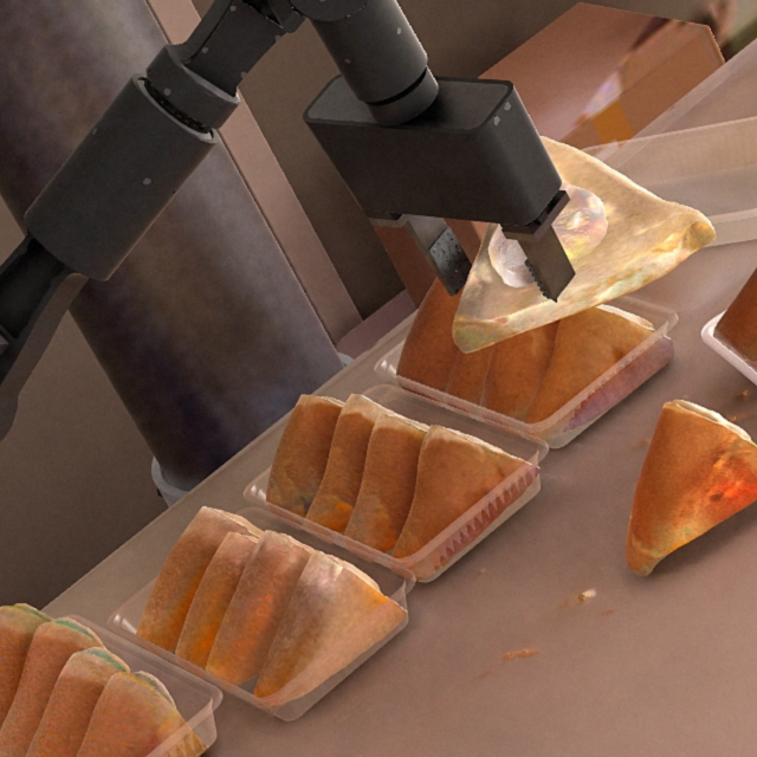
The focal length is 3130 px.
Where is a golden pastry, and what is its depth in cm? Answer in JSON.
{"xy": [687, 493], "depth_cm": 181.0}
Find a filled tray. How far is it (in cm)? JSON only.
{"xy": [133, 609], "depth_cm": 201.6}
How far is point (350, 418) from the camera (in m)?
2.007
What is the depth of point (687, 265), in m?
2.126
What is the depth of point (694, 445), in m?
1.814
